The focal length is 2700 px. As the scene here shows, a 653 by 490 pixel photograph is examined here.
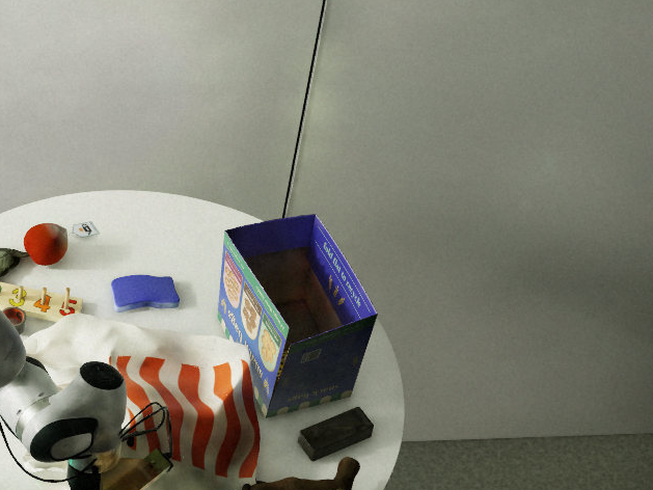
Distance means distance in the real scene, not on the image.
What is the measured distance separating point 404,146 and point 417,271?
0.382 m

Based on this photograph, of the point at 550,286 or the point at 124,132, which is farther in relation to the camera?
the point at 550,286

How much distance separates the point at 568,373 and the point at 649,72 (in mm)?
922

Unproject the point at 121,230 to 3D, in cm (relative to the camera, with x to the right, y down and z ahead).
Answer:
(-37.0, -2.5, 488.7)

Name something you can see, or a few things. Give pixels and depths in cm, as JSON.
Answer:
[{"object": "small dark rectangular block", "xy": [331, 437], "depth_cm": 459.1}, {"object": "blue block", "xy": [120, 289], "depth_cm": 476.7}]

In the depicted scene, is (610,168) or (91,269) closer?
(91,269)

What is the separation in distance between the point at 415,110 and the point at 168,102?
487 millimetres

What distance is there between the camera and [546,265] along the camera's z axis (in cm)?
564.4

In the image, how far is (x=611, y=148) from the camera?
212.76 inches

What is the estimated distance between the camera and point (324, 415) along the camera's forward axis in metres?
4.661

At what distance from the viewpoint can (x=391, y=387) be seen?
472.5cm

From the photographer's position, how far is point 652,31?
517.2 centimetres

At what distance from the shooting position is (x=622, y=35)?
516.8cm

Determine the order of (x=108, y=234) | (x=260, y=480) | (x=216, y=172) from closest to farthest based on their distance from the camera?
(x=260, y=480), (x=108, y=234), (x=216, y=172)

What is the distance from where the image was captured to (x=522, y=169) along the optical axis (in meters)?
5.410

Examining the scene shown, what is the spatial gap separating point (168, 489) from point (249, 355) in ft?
1.013

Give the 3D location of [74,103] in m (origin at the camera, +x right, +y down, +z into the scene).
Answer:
(-0.475, -0.267, 5.078)

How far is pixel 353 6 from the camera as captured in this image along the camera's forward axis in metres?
5.002
